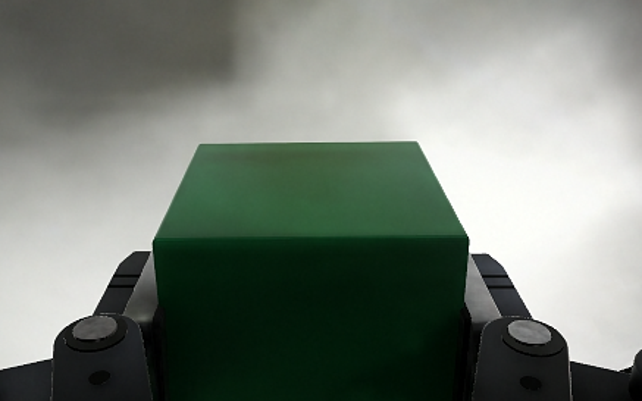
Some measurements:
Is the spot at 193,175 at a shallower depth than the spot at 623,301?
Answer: yes
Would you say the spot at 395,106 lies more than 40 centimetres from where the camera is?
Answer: no
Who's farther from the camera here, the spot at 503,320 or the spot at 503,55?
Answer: the spot at 503,55
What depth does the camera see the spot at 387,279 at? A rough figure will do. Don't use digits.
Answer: ten centimetres
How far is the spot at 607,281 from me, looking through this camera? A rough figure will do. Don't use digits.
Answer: twenty-eight centimetres
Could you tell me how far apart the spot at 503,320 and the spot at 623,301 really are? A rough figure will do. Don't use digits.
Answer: twenty-one centimetres
